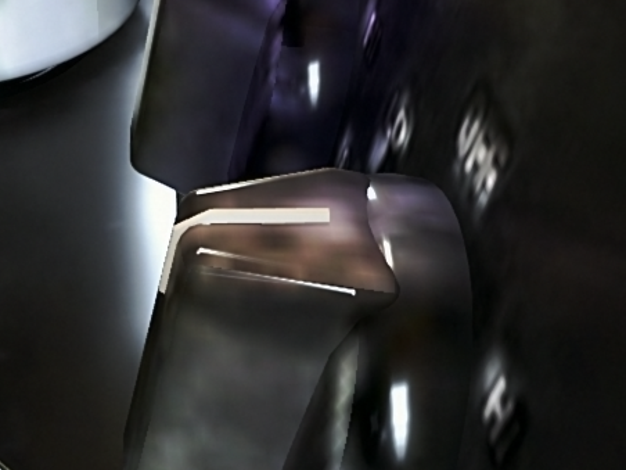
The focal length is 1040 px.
How far is the range knob at (x=265, y=114) from where the picture was taken (centimeters)? Answer: 16.3 centimeters
Quick one: depth of the surface at (x=208, y=203) (centimeters)? Answer: 11.0 centimeters
Can you tell how far the surface at (x=472, y=42) is from the camera (centimeters)? Answer: 11.6 centimeters
How much distance separates the camera from the surface at (x=502, y=336) (centimeters)? Answer: 9.8 centimeters
Estimate the real-world distance between the range knob at (x=265, y=114) and the surface at (x=74, y=289). Answer in centimeters. Answer: 32.7 centimeters
Estimate the distance from the camera to the surface at (x=74, y=289). Answer in centimeters. Answer: 47.0 centimeters
